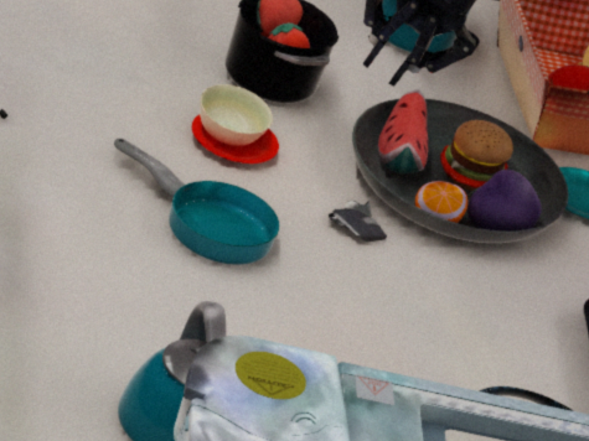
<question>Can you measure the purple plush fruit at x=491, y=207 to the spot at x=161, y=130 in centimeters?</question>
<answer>36</answer>
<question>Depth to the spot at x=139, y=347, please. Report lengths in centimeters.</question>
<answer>263</answer>
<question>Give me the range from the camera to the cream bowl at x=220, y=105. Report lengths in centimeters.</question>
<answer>299</answer>
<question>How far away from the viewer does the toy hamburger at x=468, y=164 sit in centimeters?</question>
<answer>300</answer>
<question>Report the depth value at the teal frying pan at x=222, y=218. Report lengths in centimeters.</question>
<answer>284</answer>
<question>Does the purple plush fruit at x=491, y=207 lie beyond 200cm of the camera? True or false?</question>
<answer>True</answer>
